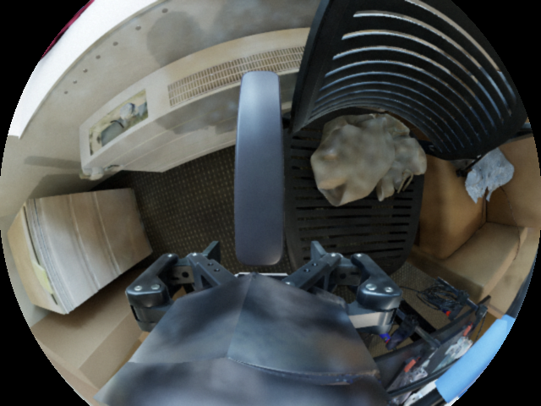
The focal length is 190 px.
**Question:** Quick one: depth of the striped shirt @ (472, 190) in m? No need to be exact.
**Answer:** 0.45 m.

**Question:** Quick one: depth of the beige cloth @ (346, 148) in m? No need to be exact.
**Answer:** 0.37 m.

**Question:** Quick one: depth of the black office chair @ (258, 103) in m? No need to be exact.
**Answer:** 0.19 m.

